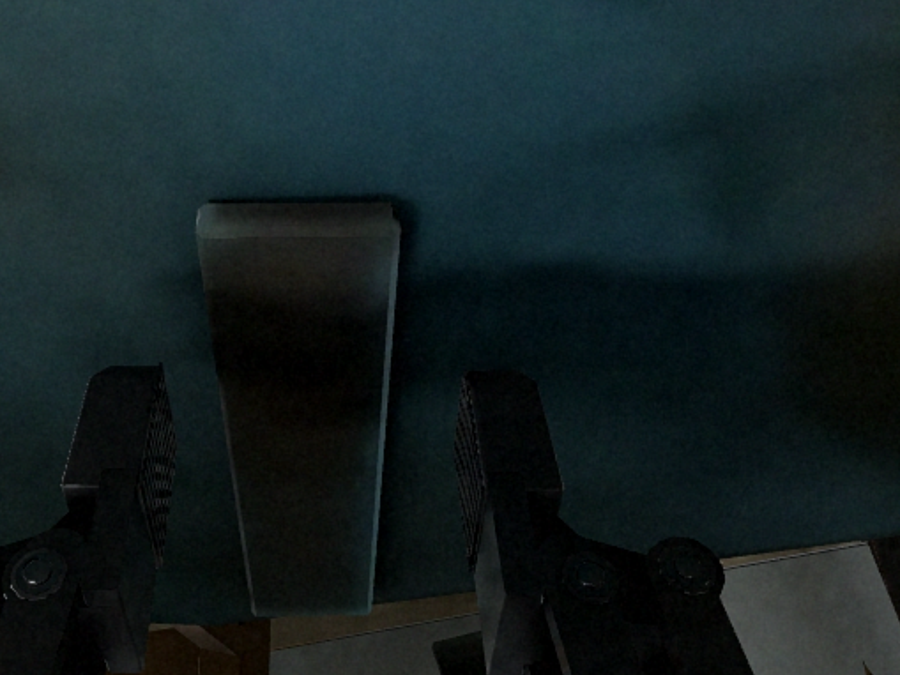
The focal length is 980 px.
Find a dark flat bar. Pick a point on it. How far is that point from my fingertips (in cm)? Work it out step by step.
Where the fingertips would meet: at (314, 402), depth ≈ 12.6 cm
Dark flat bar: at (296, 370), depth ≈ 14.5 cm
Forward = object depth - fingertip depth = 14.5 - 12.6 = 1.9 cm
Right of the fingertips ≈ -0.3 cm
Down from the fingertips ≈ -0.1 cm
Distance = √(forward² + right² + down²) = √(1.9² + (-0.3)² + (-0.1)²) = 1.9 cm
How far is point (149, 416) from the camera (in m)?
0.113
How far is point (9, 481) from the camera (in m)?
0.183
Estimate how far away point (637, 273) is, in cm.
13.9
